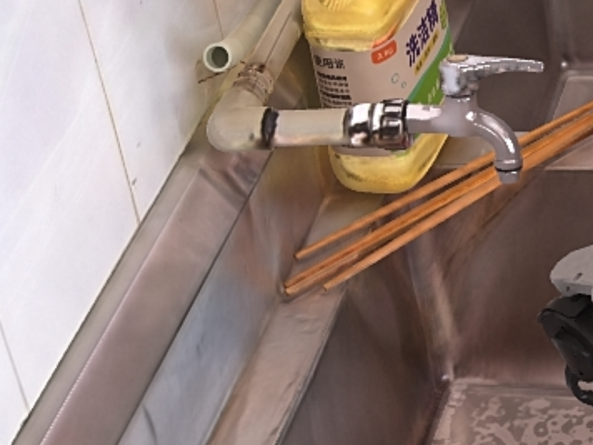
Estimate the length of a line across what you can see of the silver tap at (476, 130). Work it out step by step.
Real size ≈ 7.4 cm
Edges: (428, 105), (522, 155)
Apparent size = √((522 − 428)² + (155 − 105)²) = 106 px
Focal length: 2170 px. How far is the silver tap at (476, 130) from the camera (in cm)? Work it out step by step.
Distance = focal length × real size ÷ apparent size = 2170 × 7.4 ÷ 106 = 151.5 cm
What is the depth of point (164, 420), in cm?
145.5
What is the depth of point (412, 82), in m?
1.662
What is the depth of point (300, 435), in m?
1.563
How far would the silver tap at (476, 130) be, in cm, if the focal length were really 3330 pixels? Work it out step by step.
Distance = focal length × real size ÷ apparent size = 3330 × 7.4 ÷ 106 = 232.5 cm
